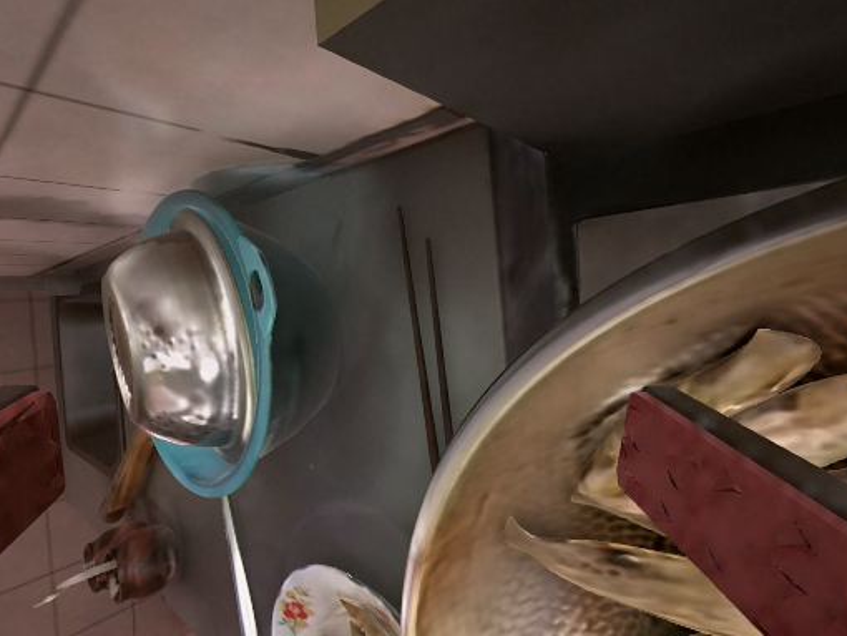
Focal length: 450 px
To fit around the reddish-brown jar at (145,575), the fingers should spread 3.9 inches.
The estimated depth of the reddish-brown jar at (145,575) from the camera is 22.0 inches.
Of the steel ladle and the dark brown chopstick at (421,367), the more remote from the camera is the steel ladle.
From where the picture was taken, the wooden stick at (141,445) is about 23.6 inches away.
